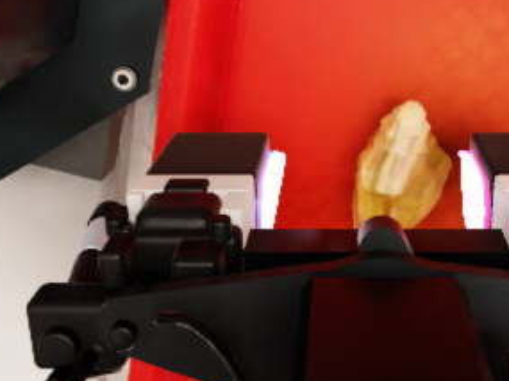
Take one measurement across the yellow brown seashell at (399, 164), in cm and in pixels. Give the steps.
Physical span ≈ 3.0 cm
Edges: (357, 164), (451, 164)
Span in pixels = 451 - 357 = 94 px
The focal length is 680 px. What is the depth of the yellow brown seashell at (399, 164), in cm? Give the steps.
Distance = focal length · physical span / span in pixels = 680 · 3.0 / 94 = 21.7 cm
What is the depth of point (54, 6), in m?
0.189
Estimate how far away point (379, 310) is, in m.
0.109
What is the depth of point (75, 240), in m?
0.248
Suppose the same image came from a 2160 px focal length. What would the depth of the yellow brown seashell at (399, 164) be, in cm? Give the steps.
Distance = focal length · physical span / span in pixels = 2160 · 3.0 / 94 = 68.9 cm
